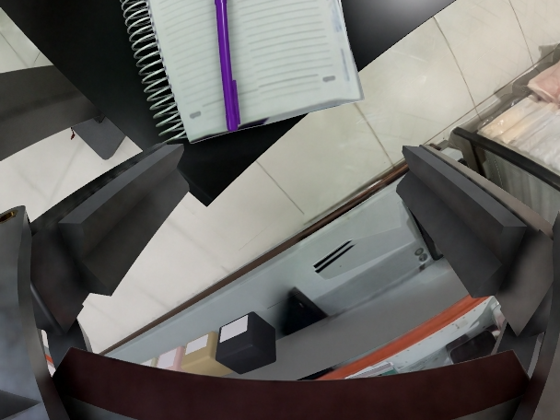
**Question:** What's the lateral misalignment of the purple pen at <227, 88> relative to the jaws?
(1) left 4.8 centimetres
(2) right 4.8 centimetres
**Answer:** (1)

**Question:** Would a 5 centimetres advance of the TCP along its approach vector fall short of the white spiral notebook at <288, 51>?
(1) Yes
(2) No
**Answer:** (1)

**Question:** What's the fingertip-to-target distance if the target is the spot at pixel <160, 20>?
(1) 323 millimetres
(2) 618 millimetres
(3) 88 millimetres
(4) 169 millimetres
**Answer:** (4)

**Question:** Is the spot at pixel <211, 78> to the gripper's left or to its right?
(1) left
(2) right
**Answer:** (1)

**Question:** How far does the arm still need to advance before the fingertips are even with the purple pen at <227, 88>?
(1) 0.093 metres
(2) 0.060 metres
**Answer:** (1)

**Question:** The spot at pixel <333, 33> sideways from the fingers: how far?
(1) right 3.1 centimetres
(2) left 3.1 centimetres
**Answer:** (1)

